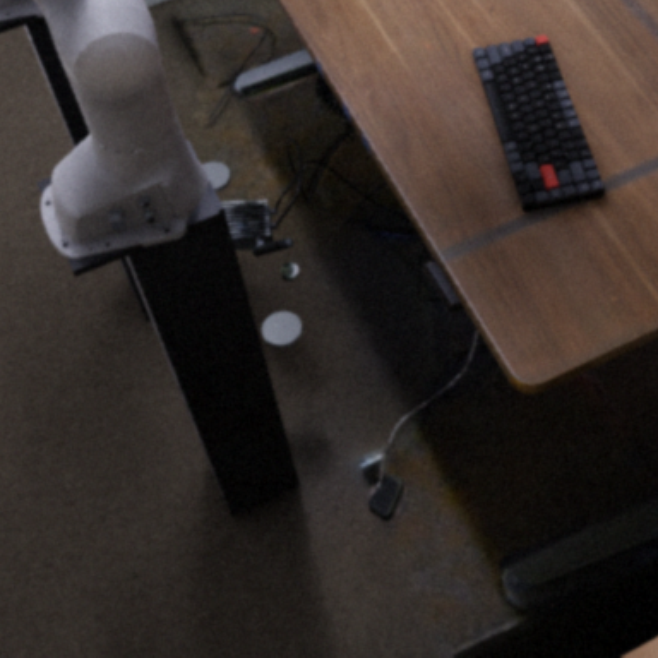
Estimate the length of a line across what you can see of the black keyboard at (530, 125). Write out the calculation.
Actual size ≈ 11.6 cm
Endpoints: (498, 136), (575, 111)
Size in the image = sqrt((575 - 498)^2 + (136 - 111)^2) = 81 px
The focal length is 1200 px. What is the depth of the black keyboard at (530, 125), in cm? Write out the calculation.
Distance = focal length * actual size / size in the image = 1200 * 11.6 / 81 = 171.9 cm
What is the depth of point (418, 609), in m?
2.177
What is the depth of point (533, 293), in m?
1.534
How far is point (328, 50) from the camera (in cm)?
180.4
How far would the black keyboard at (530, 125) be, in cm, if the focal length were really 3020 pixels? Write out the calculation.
Distance = focal length * actual size / size in the image = 3020 * 11.6 / 81 = 432.5 cm
